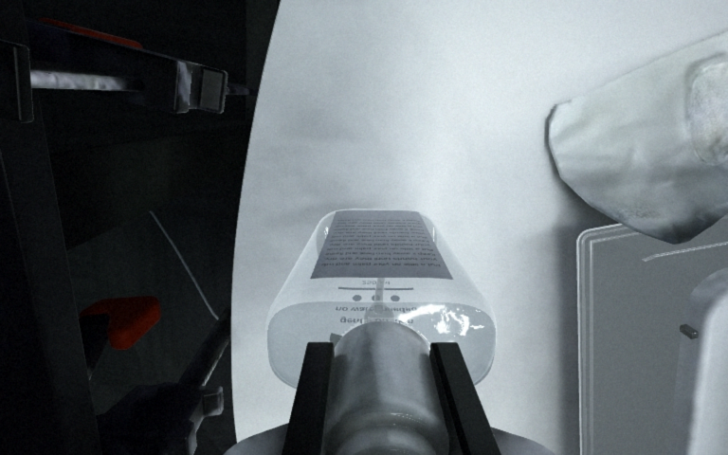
> What's nearer the camera in this picture, the surface at (685, 56) or the surface at (145, 131)?
a) the surface at (145, 131)
b) the surface at (685, 56)
b)
> What distance separates the surface at (368, 385) from the surface at (145, 131)?
a) 93.8 cm
b) 47.3 cm
b)
> How far do you reckon the surface at (364, 203) is from the surface at (81, 203)?
a) 23.9 cm
b) 38.5 cm
a)
> How far is it from the surface at (182, 239) over to the surface at (714, 170)?
a) 161.6 cm
b) 113.4 cm
b)
> How far does the surface at (714, 170) lie from the point of view of this shot?
a) 81.2 cm
b) 24.0 cm
c) 44.2 cm
d) 13.1 cm
b)
